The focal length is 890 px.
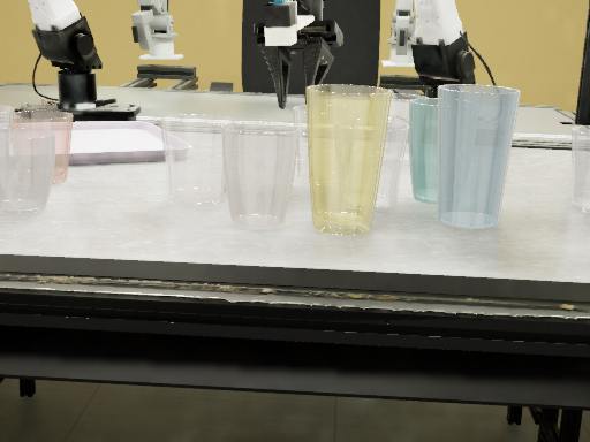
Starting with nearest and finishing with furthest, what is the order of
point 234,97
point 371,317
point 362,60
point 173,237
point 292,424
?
1. point 371,317
2. point 173,237
3. point 234,97
4. point 292,424
5. point 362,60

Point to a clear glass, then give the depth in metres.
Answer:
(249, 190), 0.872 metres

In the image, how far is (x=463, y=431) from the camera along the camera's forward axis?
2108 millimetres

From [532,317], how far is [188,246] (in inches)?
12.25

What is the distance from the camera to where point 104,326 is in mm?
744

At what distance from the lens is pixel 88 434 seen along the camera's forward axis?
2024mm

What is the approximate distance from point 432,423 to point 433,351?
1.396 metres

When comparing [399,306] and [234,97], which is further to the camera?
[234,97]

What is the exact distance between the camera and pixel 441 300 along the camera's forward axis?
758 millimetres

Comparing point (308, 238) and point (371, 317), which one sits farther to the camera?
point (308, 238)

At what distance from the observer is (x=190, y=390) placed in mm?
2262

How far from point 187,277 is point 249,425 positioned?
1.386 m

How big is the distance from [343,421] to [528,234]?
4.298 ft

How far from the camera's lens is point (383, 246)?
846 mm

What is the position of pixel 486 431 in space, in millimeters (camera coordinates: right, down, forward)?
(453, 496, 2112)

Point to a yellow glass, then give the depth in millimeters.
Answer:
[357,161], 855 millimeters

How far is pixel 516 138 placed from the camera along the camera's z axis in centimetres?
149.9

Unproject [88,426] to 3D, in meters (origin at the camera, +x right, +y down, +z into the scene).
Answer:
(-0.476, 0.474, 2.061)

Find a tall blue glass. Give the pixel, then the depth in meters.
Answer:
[473,202], 0.913 meters

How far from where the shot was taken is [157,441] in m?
2.005
